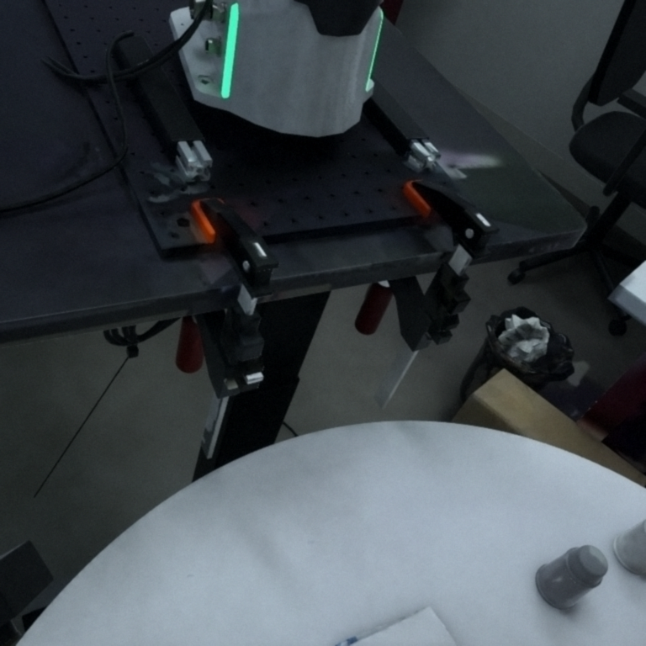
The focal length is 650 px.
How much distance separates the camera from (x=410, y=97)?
2.529ft

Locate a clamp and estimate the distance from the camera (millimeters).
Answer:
(225, 352), 532 millimeters

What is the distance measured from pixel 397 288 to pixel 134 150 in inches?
10.92

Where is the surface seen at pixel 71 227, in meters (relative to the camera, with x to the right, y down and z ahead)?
(-0.186, -0.071, 0.484)

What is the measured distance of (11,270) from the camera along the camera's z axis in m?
0.442

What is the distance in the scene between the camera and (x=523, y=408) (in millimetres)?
1171

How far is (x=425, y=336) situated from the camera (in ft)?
2.079

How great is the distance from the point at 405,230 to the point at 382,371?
1.214m

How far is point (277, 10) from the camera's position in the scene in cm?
50.8

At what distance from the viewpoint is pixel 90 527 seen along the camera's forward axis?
1.301 m

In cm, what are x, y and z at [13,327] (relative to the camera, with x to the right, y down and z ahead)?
(-19.8, 0.3, 41.9)

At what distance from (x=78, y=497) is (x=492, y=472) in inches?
37.17

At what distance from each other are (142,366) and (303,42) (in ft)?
3.922

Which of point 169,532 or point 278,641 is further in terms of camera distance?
point 169,532

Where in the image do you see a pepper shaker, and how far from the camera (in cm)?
[567,587], 60.4 cm

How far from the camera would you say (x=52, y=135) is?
1.801 feet

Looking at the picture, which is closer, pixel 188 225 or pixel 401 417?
pixel 188 225

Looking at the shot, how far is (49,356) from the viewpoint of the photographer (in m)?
1.539

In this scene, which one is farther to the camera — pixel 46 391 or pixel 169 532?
pixel 46 391
